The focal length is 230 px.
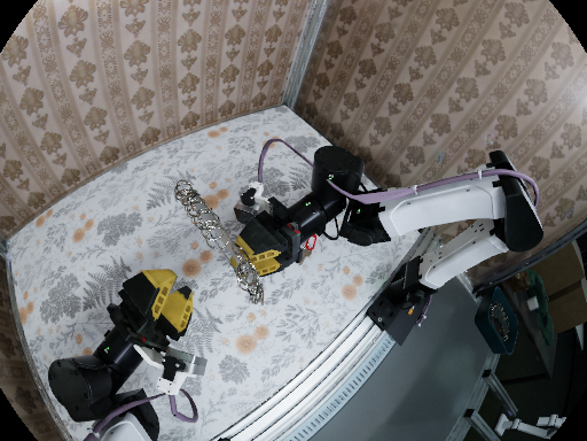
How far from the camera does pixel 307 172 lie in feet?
2.24

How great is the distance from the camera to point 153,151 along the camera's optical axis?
58.3 cm

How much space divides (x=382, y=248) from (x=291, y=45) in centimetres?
74.1

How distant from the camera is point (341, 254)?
1.861 ft

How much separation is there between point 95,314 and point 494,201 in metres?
0.71

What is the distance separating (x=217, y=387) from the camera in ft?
1.14

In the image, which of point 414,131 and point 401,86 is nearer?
point 401,86

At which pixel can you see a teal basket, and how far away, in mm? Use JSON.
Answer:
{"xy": [503, 348], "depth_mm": 450}

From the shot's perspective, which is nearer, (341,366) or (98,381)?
(98,381)

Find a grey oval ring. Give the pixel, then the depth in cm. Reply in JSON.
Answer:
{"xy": [255, 286], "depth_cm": 20.7}

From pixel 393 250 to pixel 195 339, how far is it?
21.61 inches

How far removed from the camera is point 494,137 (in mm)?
414

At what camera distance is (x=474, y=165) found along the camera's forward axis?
19.62 inches

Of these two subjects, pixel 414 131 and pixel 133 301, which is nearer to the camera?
pixel 133 301

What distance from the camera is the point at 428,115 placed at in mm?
536

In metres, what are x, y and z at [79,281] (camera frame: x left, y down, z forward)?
(0.482, 0.138, 0.353)

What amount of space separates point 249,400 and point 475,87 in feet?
2.85

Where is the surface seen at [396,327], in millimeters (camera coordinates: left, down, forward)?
(-254, 265, 494)

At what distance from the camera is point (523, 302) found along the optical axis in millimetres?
697
